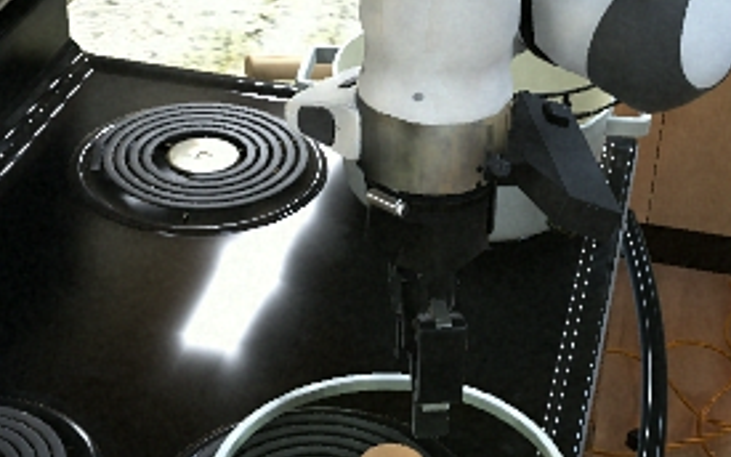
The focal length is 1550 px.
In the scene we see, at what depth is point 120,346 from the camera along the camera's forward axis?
1.20 m

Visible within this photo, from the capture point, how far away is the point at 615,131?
4.270ft

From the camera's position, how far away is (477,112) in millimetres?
847

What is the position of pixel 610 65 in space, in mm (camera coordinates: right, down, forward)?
(131, -88, 828)

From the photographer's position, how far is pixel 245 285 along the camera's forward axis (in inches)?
50.00

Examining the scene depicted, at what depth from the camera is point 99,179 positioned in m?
1.42

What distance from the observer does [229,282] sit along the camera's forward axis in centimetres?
127.3

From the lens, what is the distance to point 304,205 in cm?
137.2

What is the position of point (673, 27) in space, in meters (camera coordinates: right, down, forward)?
(0.162, -0.106, 0.805)

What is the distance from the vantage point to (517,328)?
123.0 cm

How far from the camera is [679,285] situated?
2872 mm

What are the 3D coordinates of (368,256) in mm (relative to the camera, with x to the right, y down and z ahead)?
(3, 23, 1310)
